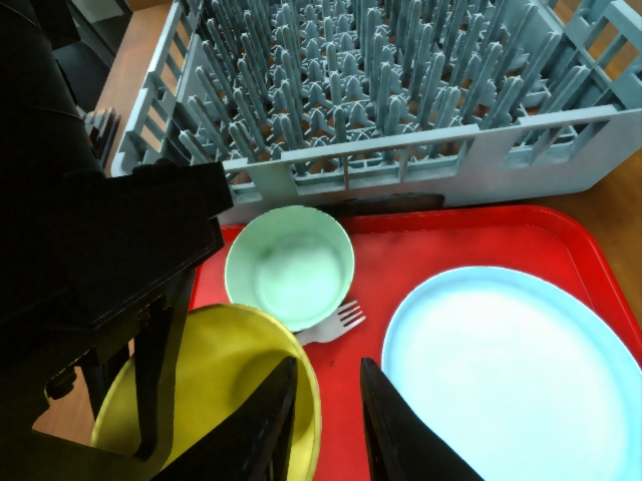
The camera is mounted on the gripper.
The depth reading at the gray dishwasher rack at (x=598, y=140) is 0.205 m.
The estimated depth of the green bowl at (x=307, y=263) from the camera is 0.271 m.
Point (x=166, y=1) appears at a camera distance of 0.598 m.
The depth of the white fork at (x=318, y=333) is 0.239 m.
